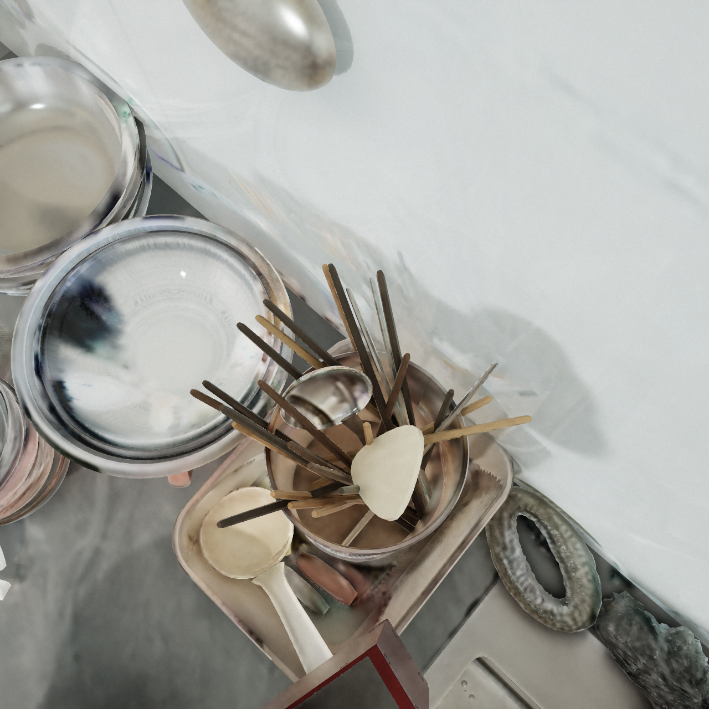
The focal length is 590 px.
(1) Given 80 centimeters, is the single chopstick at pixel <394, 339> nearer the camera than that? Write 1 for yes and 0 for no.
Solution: 1
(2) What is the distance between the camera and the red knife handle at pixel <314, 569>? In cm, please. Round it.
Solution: Depth: 49 centimeters.
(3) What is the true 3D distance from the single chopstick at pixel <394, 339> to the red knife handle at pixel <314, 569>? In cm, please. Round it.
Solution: It's about 24 centimeters.
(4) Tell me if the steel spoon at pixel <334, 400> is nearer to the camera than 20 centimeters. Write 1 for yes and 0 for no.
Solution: 0
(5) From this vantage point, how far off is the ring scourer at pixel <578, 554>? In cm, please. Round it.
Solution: 48 centimeters from the camera.
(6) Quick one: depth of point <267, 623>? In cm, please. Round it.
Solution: Approximately 46 centimeters.
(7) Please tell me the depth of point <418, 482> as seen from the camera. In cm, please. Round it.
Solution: 46 centimeters or so.
